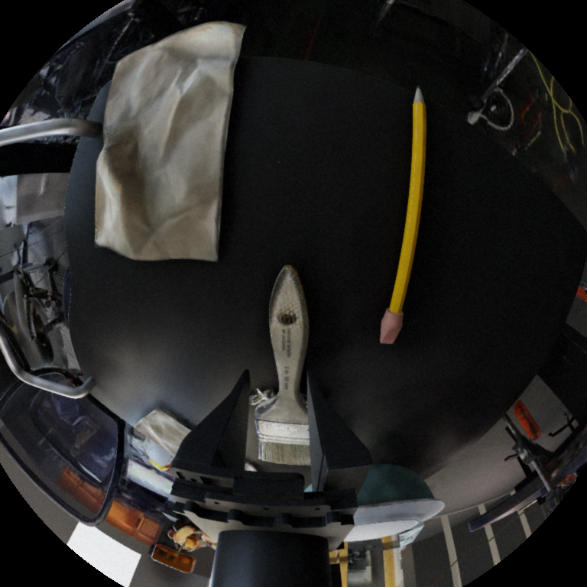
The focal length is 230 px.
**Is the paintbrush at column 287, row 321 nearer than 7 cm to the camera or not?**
no

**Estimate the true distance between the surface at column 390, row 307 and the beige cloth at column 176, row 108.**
17.9 cm

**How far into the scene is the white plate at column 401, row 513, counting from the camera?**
13.0 cm

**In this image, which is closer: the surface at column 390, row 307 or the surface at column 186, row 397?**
the surface at column 390, row 307

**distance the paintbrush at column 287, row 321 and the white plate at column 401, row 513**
21.3 cm

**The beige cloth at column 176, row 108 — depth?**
9.5 cm

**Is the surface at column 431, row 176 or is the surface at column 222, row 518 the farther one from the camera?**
the surface at column 431, row 176

